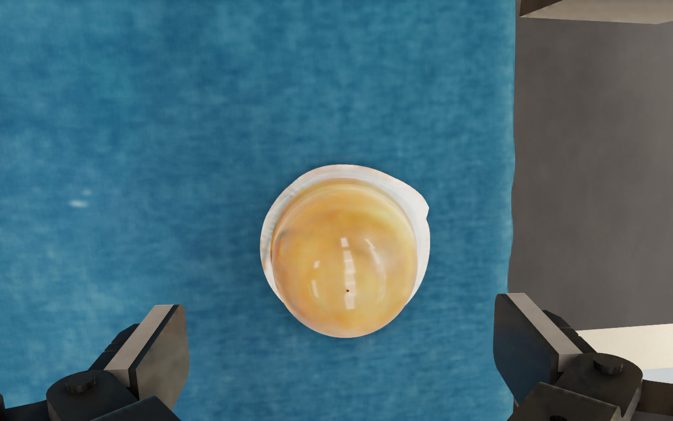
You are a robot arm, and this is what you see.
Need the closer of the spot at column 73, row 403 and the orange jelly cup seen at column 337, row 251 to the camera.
the spot at column 73, row 403
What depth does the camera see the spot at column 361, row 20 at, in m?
0.258 m
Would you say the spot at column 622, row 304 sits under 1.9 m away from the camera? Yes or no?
yes
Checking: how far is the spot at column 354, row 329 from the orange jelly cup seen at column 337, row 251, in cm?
3.7 cm
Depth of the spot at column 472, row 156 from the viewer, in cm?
27.3 cm
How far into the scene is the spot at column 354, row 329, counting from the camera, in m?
0.234 m
